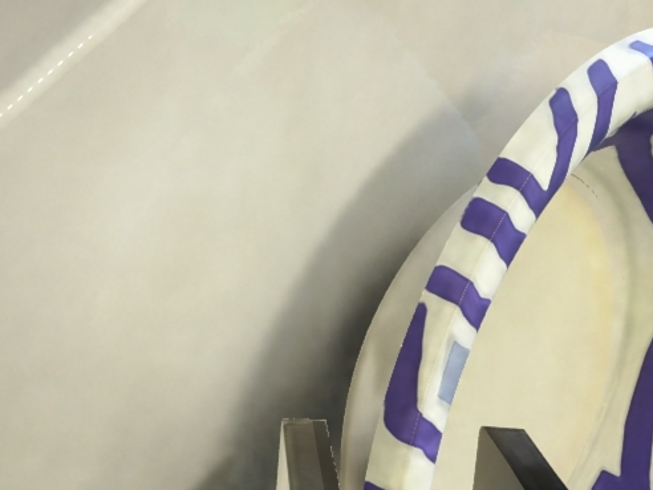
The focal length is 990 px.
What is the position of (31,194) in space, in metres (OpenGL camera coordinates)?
(-0.032, 0.005, -0.105)

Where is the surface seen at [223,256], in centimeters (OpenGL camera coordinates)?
(-1.5, -0.2, -13.9)

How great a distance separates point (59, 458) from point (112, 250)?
0.093 feet

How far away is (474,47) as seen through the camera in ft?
0.600

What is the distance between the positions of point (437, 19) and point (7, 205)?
0.090 metres

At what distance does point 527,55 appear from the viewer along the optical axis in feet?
0.670

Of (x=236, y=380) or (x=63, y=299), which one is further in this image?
(x=236, y=380)

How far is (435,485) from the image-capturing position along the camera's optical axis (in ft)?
0.686

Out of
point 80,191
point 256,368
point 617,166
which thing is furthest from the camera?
point 617,166

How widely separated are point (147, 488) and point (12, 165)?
6.1 centimetres

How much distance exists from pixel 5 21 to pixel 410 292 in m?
0.084

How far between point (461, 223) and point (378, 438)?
33 millimetres

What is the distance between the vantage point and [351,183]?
16.2cm

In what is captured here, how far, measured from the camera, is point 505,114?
20.5 centimetres

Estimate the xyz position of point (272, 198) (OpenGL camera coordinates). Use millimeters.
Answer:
(-8, 7, -145)

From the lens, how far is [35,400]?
117mm

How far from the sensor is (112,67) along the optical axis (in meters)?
0.109

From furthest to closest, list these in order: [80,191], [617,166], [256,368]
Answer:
[617,166] → [256,368] → [80,191]

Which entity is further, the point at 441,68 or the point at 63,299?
the point at 441,68

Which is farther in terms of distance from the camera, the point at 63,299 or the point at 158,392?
the point at 158,392

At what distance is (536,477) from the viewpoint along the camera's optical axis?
5.82 inches

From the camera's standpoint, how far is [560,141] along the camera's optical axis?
14.9 centimetres
